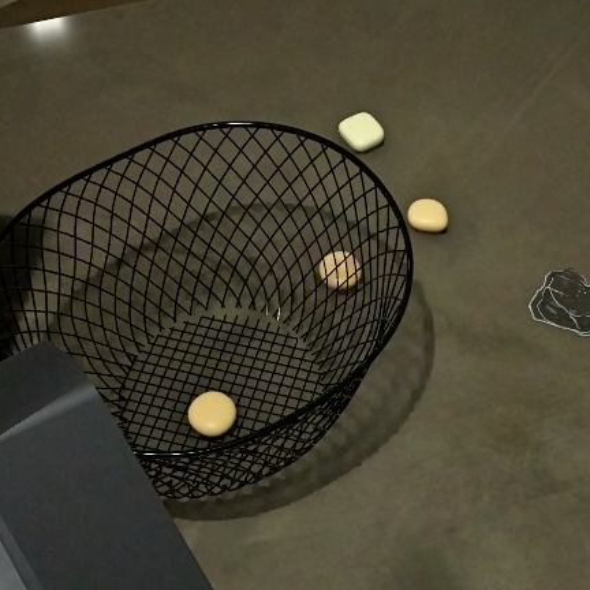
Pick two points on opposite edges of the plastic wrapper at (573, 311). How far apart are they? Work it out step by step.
True span ≈ 2.8 cm
Edge pixels: (565, 328), (587, 283)
Span in pixels = √((587 - 565)² + (328 - 283)²) = 50 px
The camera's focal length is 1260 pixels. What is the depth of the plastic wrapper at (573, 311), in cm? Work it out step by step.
Distance = focal length × true span / span in pixels = 1260 × 2.8 / 50 = 70.6 cm
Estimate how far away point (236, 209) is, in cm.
73.6
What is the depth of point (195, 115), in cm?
77.9
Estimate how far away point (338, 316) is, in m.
0.70
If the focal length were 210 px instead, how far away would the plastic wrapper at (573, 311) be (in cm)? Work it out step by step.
Distance = focal length × true span / span in pixels = 210 × 2.8 / 50 = 11.8 cm
